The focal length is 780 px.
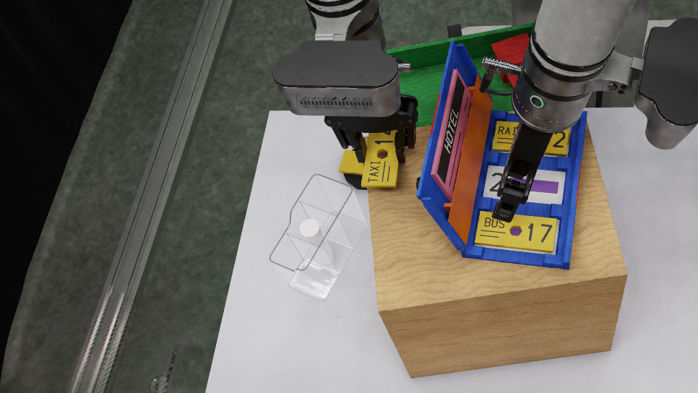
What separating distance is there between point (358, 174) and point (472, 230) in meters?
0.347

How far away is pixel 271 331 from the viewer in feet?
3.332

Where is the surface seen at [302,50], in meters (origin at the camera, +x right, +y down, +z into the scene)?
(-0.036, -0.113, 0.610)

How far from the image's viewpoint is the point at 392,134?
2.699 ft

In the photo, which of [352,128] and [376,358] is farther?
[376,358]

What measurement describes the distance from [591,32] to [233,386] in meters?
0.668

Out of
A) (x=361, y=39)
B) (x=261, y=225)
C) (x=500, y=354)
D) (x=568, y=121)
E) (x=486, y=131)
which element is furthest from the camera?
(x=261, y=225)

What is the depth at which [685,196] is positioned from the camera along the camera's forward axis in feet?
3.230

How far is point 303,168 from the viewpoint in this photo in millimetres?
1135

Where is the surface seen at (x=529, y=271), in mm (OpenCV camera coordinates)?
(174, 72, 747)

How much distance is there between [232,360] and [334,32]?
1.753ft

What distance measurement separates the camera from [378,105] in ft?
1.946

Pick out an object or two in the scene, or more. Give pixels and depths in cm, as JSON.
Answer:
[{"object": "folder", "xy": [458, 226], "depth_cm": 73.4}]

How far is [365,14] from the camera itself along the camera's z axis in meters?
0.634

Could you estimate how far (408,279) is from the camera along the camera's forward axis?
77.0 cm

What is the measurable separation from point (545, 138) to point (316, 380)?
48.4 cm

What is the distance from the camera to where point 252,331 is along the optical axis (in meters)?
1.022

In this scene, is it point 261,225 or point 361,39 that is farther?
point 261,225
